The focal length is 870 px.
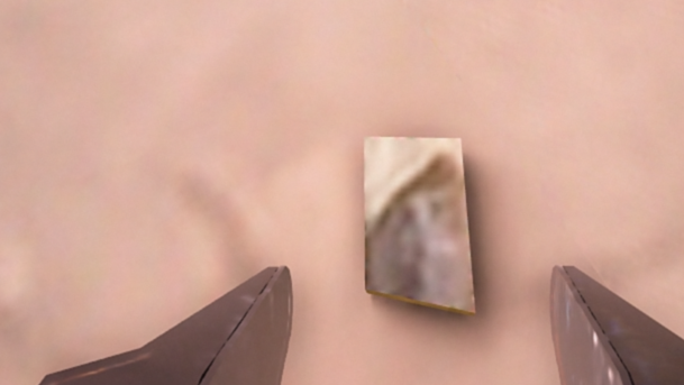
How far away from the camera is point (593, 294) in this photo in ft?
0.262

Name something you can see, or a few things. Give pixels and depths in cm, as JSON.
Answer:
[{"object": "small mottled chip", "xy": [413, 259], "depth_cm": 11.4}]

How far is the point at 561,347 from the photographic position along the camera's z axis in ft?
0.285

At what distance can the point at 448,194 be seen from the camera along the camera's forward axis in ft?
0.379

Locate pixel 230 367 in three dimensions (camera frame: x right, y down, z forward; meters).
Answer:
(-0.009, 0.014, 0.068)

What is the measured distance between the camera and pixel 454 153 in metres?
0.117

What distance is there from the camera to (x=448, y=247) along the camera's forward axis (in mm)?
114

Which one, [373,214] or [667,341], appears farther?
[373,214]

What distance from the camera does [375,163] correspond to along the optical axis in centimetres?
11.7

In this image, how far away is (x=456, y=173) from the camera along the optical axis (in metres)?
0.116

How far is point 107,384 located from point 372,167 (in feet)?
0.201

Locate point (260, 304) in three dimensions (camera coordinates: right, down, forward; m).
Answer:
(-0.007, 0.010, 0.080)

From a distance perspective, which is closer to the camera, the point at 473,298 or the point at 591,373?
the point at 591,373

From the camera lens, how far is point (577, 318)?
0.077 meters
